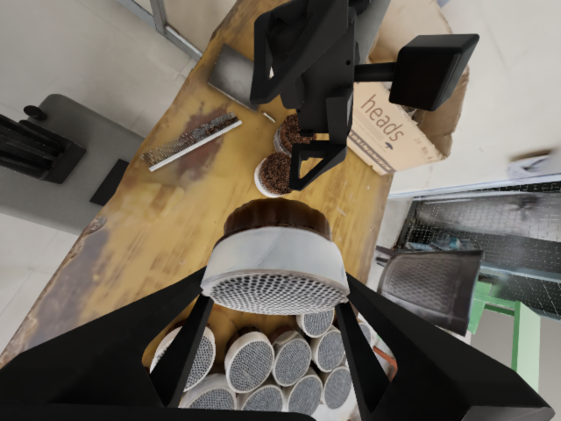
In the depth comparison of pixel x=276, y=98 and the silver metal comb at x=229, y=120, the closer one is the silver metal comb at x=229, y=120.
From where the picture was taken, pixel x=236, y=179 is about 33.3 cm away.
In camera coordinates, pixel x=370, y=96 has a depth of 31.8 cm.
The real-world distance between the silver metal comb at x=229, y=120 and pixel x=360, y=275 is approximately 51.8 cm.
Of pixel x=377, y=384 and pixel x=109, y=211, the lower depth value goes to pixel x=377, y=384.
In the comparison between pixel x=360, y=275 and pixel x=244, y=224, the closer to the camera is pixel x=244, y=224.
